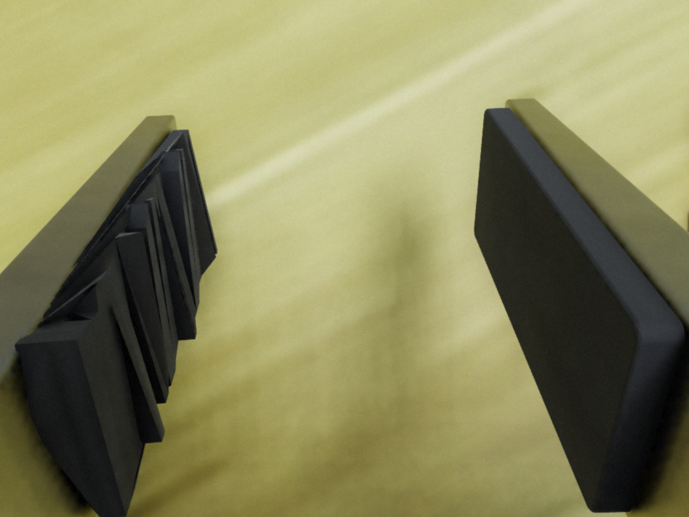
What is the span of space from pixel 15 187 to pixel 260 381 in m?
0.07

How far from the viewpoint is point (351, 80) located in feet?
0.43

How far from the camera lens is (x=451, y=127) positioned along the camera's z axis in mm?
129

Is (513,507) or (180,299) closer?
(180,299)

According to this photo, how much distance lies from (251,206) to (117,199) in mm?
66

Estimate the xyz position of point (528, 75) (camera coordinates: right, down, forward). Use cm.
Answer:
(3.8, -3.8, 13.1)

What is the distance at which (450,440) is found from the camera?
118 millimetres

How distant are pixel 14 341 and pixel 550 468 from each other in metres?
0.10

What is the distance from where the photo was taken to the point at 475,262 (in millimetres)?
124

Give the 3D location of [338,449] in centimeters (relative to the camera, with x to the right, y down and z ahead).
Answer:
(-0.1, 3.6, 11.7)

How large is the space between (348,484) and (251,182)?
2.44 inches

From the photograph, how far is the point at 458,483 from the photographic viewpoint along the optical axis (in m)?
0.12

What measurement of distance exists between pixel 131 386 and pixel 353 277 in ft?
0.23

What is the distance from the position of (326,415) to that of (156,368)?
0.207 ft

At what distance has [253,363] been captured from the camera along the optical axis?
0.12 meters

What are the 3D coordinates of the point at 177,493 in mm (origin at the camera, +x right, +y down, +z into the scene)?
(-32, 44, 116)

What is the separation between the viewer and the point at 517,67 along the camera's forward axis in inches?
5.15

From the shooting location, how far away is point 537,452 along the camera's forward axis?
0.12 m

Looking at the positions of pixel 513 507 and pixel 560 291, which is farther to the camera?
pixel 513 507

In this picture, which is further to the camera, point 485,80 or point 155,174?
point 485,80

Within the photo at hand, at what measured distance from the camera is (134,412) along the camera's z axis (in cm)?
5.6
